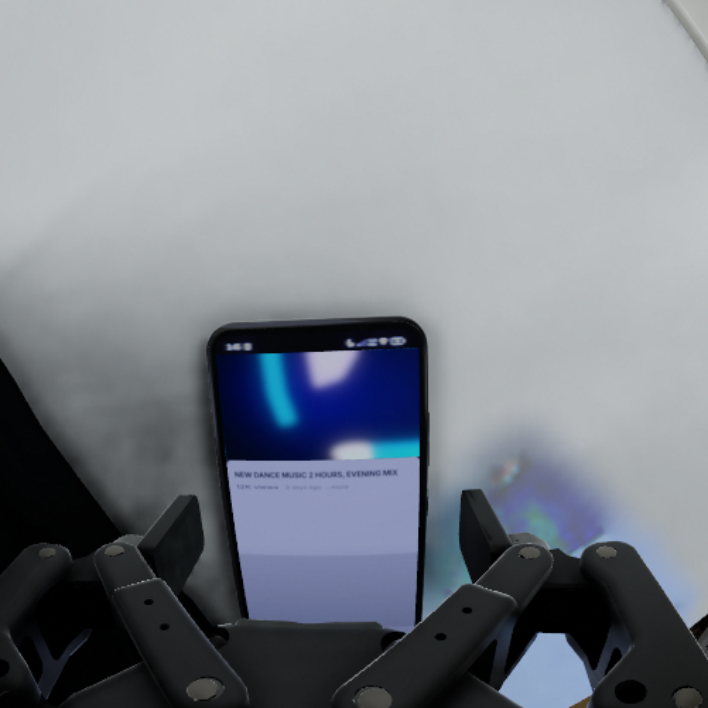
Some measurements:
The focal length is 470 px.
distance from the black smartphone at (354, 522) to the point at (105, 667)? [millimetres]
Just about 113 millimetres.

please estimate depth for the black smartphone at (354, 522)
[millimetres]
Roughly 170 millimetres.

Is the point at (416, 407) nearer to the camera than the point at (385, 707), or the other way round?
Closer: the point at (385, 707)

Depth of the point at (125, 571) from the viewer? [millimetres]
That's 95 millimetres.

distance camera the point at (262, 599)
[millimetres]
It's roughly 177 millimetres from the lens.

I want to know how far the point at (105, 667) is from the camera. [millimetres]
Approximately 134 millimetres.

